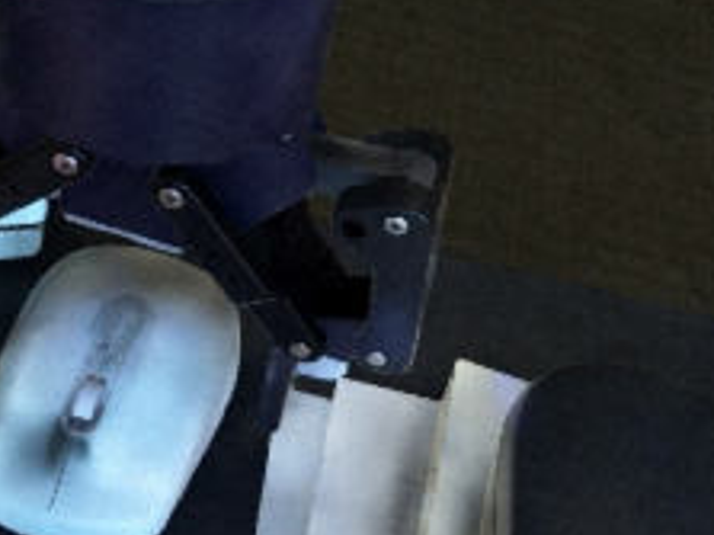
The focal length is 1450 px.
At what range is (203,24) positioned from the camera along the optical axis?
0.868ft

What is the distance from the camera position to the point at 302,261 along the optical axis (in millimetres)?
357

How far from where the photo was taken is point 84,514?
376 millimetres

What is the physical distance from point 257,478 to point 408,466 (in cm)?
4.3

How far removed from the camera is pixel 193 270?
1.393 ft

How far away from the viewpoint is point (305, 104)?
306 mm

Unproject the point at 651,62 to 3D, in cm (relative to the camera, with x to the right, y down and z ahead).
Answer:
(35.7, -24.9, 176.1)

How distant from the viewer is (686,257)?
1.555 m

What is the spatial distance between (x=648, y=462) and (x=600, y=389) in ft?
0.079

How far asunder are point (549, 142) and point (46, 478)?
1300mm

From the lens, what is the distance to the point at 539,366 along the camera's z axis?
0.459 meters

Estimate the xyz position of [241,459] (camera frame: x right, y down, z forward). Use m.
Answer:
(-0.033, 0.054, 0.414)

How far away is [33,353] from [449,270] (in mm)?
148

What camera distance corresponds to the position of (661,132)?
167.9cm
